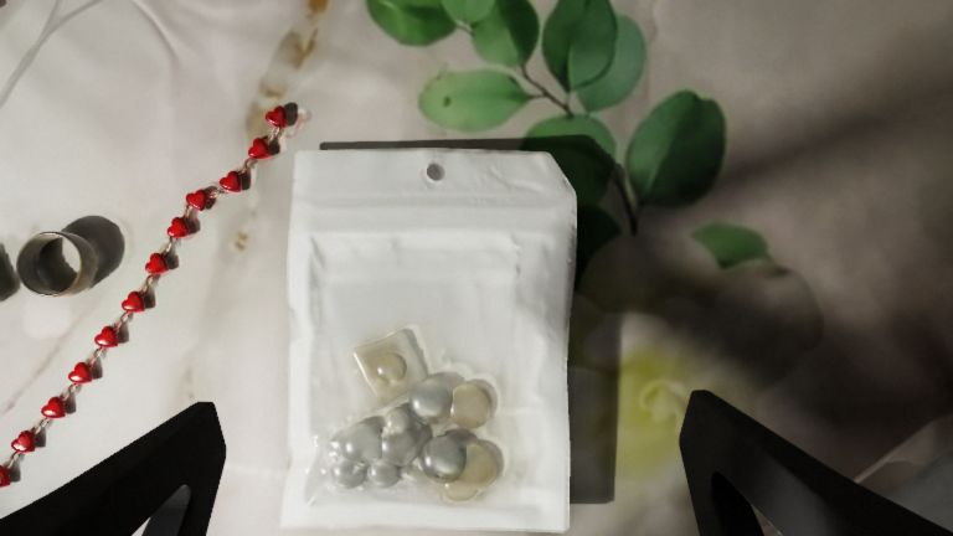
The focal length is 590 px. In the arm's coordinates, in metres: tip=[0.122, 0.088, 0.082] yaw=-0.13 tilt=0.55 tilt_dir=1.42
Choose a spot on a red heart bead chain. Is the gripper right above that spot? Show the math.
Red heart bead chain: pixel (135, 297)
Spot straight below the gripper: (454, 379)
Offset right in the picture ≈ -0.087 m
Offset up in the picture ≈ 0.021 m
Picture right, in the arm's axes = (cos(yaw), sin(yaw)) = (cos(-0.13), sin(-0.13)) = (0.992, -0.130)
Picture up, in the arm's axes = (-sin(yaw), cos(yaw)) = (0.130, 0.992)
Move = offset right × picture right + offset up × picture up = -0.087 × (0.992, -0.130) + 0.021 × (0.130, 0.992) = (-0.084, 0.032) m
Goal = tip + move = (0.122, 0.088) + (-0.084, 0.032) = (0.038, 0.120) m
Length of the move = √((-0.084)² + 0.032²) = 0.090 m
Lined up (within 0.02 m)? 0.090 ≥ 0.02, so no
